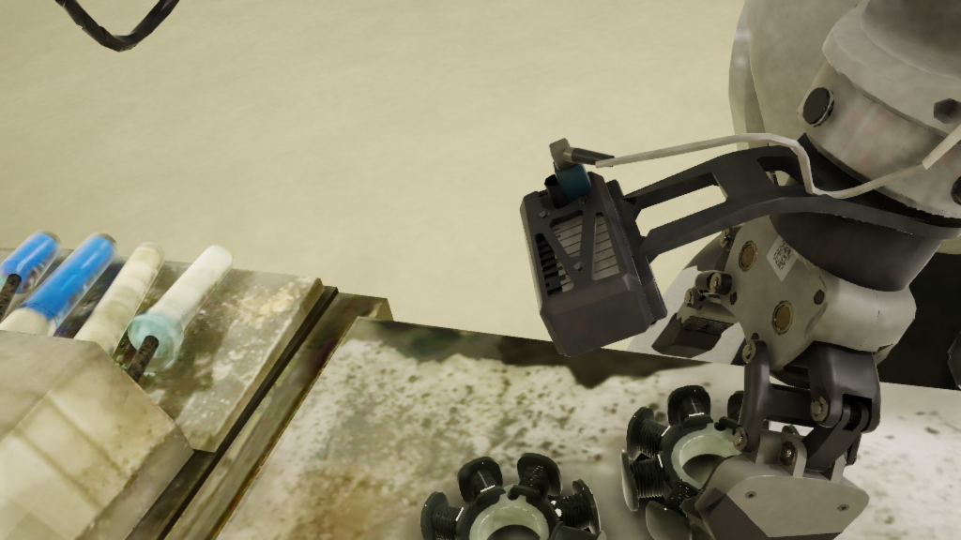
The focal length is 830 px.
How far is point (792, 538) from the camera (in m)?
0.32
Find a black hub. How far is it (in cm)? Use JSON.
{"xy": [541, 479], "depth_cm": 39.6}
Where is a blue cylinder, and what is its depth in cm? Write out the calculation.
Position in the image: (61, 297)
Edges: (48, 276), (76, 304)
Apparent size = sqrt((76 - 48)^2 + (304 - 276)^2) = 40 px
Real size: about 2.6 cm
Depth = focal length * real size / apparent size = 830 * 2.6 / 40 = 54.0 cm
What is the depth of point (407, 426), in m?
0.47
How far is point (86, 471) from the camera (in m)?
0.42
